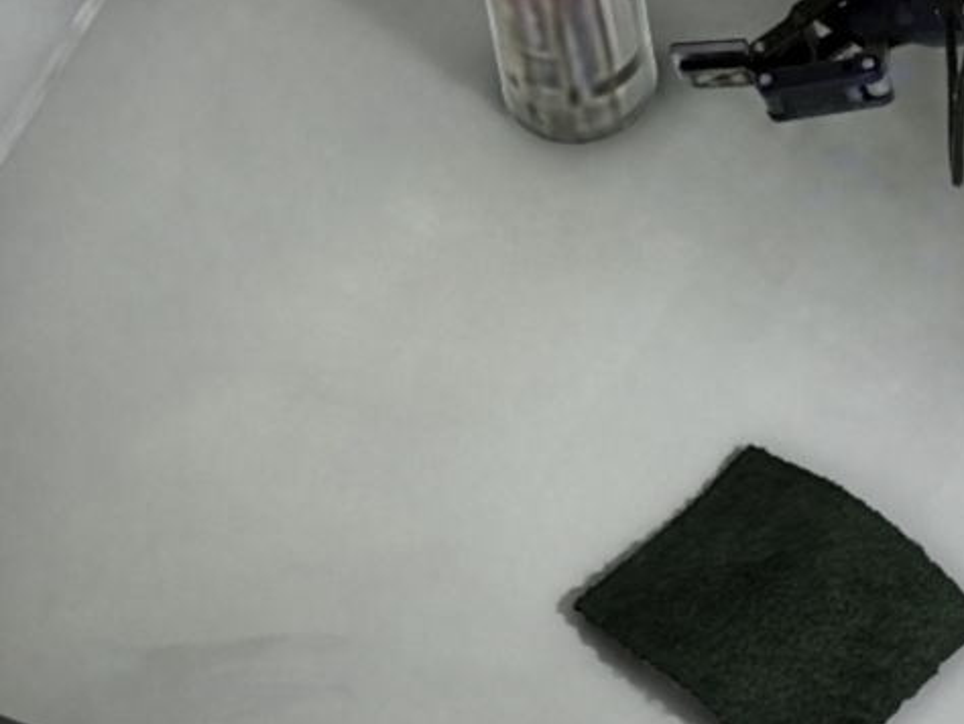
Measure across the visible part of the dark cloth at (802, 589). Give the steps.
Real size ≈ 11.8 cm
Edge pixels: (697, 699), (878, 510)
Size in pixels = √((878 - 697)² + (699 - 510)²) = 262 px
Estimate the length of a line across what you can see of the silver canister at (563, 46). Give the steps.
Real size ≈ 7.2 cm
Edge pixels: (496, 58), (648, 31)
Size in pixels = √((648 - 496)² + (58 - 31)²) = 154 px
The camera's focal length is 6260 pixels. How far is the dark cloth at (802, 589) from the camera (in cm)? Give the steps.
Depth = focal length · real size / size in pixels = 6260 · 11.8 / 262 = 281.9 cm
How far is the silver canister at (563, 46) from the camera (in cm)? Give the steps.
Depth = focal length · real size / size in pixels = 6260 · 7.2 / 154 = 292.7 cm
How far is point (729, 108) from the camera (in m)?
2.948
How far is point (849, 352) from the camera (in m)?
2.860
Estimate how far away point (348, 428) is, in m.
2.856
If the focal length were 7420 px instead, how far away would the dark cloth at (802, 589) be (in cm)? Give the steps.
Depth = focal length · real size / size in pixels = 7420 · 11.8 / 262 = 334.2 cm
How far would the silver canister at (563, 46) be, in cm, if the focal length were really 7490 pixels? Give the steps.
Depth = focal length · real size / size in pixels = 7490 · 7.2 / 154 = 350.2 cm
